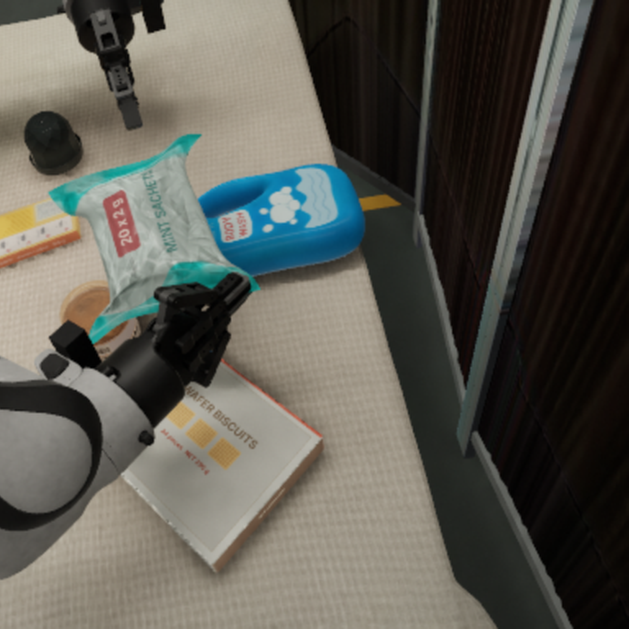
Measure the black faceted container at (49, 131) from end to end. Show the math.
Physical size ≈ 8.1 cm
Edge pixels: (36, 113), (63, 165)
Size in the image = √((63 - 36)² + (165 - 113)²) = 59 px
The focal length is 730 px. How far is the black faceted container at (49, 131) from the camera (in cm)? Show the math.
Depth = focal length · physical size / size in the image = 730 · 8.1 / 59 = 100.2 cm
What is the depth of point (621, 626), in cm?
98.0
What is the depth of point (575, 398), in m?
0.926
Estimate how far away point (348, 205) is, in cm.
86.2
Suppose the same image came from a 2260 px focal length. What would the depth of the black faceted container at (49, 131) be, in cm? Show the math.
Depth = focal length · physical size / size in the image = 2260 · 8.1 / 59 = 310.3 cm
